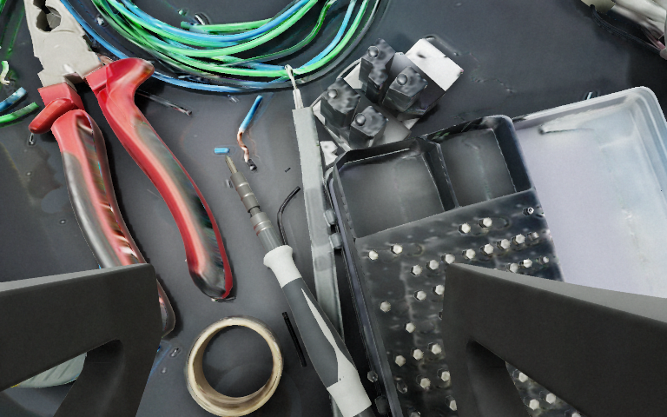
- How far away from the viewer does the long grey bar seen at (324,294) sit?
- About 226 mm
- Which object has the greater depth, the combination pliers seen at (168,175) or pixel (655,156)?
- Pixel (655,156)
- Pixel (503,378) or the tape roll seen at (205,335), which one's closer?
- Pixel (503,378)
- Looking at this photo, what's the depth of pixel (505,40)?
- About 272 mm
